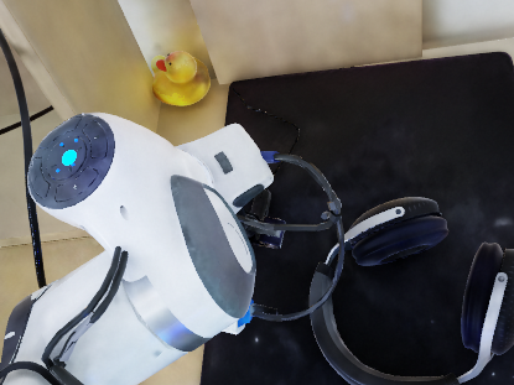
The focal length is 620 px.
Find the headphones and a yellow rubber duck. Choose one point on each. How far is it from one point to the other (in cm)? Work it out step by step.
Headphones: pixel (493, 281), depth ~ 57.5 cm
Yellow rubber duck: pixel (185, 88), depth ~ 86.4 cm
Offset across the image ~ 41.3 cm
Depth offset = 86.4 - 57.5 = 28.9 cm
Total distance = sqrt(offset across the image**2 + depth offset**2) = sqrt(41.3**2 + 28.9**2) = 50.4 cm
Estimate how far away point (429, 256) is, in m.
0.705
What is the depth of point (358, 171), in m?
0.765
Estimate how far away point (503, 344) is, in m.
0.572
